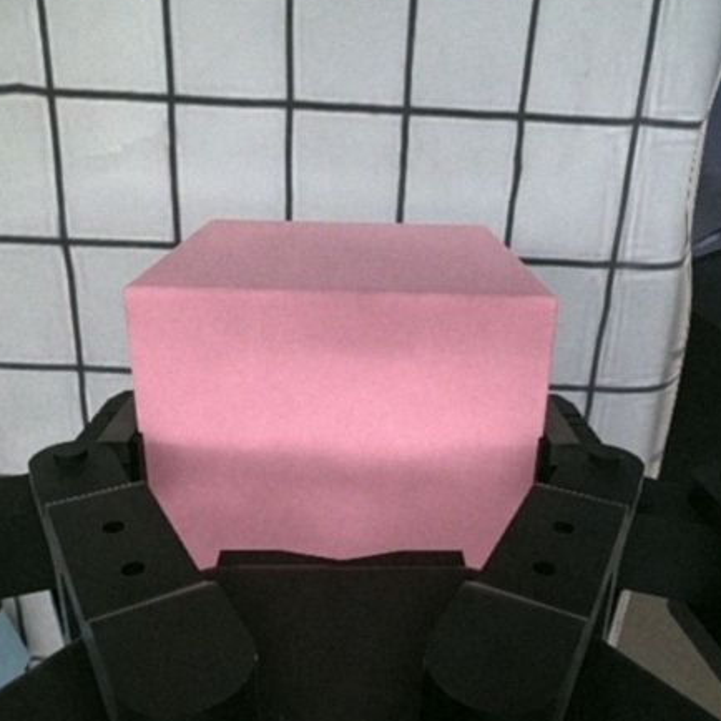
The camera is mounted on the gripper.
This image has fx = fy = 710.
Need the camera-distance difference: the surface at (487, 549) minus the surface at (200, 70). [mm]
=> Approx. -101 mm
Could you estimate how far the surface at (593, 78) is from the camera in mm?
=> Approx. 230 mm
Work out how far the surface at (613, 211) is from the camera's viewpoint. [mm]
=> Approx. 244 mm
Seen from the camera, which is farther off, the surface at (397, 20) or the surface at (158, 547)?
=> The surface at (397, 20)
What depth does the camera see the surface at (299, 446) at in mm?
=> Approx. 121 mm
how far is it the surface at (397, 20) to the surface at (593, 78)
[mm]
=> Approx. 66 mm
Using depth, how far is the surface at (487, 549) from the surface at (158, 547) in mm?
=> Approx. 68 mm
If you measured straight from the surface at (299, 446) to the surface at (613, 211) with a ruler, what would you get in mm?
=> Approx. 170 mm
